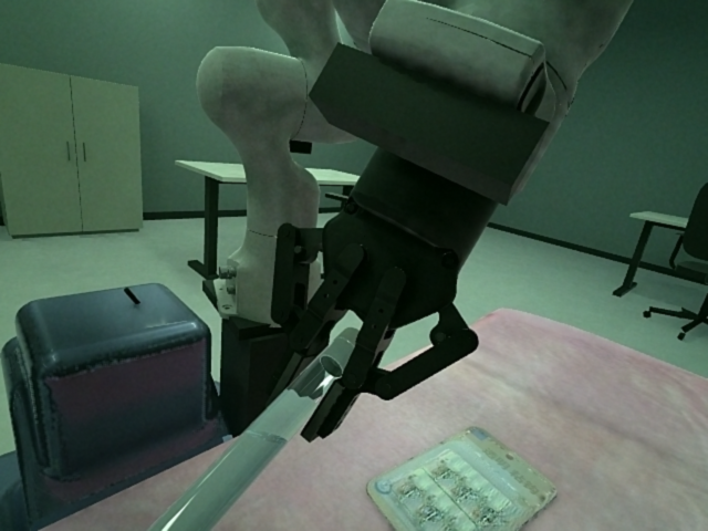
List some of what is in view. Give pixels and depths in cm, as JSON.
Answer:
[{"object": "slender cylinder", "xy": [261, 434], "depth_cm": 18.9}]

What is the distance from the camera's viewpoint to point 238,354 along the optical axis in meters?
0.63

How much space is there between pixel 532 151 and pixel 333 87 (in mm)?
81

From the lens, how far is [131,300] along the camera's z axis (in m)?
0.59

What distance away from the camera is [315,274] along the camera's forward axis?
0.66 meters

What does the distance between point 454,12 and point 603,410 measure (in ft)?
1.87

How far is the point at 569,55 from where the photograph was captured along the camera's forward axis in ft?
0.60

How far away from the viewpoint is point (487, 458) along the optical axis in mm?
413

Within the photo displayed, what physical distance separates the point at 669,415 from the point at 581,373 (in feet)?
0.38

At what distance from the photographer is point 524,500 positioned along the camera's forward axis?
1.208ft

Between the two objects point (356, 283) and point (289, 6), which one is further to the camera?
point (289, 6)

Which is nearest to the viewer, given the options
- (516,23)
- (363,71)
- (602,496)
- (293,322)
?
(363,71)

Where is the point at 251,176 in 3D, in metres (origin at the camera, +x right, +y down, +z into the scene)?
(-0.147, -0.127, 0.560)

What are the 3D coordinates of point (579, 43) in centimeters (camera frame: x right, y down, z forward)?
(10.8, -10.6, 18.7)

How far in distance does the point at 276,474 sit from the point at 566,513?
0.896 ft

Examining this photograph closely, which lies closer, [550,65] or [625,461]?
[550,65]

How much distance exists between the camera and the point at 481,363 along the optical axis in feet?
1.99

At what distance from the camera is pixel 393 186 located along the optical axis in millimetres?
189
